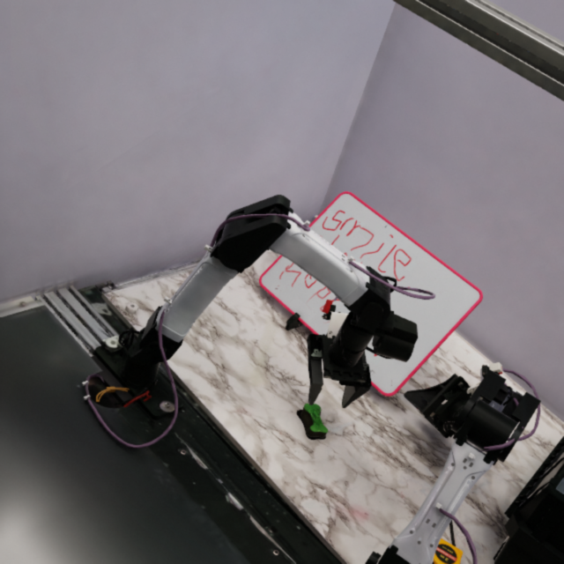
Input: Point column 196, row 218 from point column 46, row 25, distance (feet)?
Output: 2.2ft
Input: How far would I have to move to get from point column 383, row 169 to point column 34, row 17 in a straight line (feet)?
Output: 3.3ft
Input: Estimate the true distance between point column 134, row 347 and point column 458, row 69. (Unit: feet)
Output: 3.1ft
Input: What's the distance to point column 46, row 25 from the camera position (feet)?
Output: 4.8ft
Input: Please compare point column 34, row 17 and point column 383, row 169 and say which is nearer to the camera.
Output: point column 34, row 17
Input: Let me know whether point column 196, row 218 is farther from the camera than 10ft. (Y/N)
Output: N
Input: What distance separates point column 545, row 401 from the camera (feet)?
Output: 6.6ft
